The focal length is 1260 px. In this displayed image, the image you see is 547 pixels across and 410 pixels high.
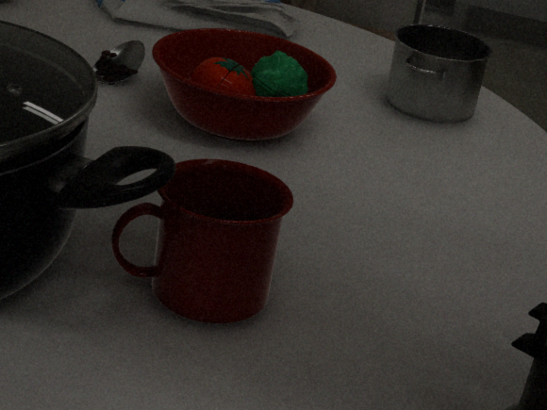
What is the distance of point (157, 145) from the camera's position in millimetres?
1054

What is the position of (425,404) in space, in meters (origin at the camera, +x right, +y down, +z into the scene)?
(0.095, 0.124, 0.780)

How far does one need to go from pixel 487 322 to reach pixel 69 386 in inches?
11.98

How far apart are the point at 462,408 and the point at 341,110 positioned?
0.458 meters

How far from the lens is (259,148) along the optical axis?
1080 millimetres

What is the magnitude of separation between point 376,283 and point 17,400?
0.959ft

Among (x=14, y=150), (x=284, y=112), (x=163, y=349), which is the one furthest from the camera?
(x=284, y=112)

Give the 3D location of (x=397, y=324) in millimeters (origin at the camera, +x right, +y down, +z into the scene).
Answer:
(85, 82, 859)

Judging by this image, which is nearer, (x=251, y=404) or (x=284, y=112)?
(x=251, y=404)

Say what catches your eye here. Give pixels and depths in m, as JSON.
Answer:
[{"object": "steel pot", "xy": [440, 88], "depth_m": 1.171}, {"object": "loose coffee beans", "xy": [110, 69], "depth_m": 1.169}, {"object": "red mug", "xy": [226, 216], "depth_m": 0.872}]

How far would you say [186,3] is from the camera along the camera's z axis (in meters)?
1.332

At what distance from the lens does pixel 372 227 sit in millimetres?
981

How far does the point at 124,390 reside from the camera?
29.38 inches

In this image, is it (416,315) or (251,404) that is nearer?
(251,404)

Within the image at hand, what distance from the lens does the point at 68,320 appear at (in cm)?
80.3

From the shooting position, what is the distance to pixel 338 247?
3.097 ft

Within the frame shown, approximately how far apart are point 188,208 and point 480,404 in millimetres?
236

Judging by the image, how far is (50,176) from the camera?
76.8 cm
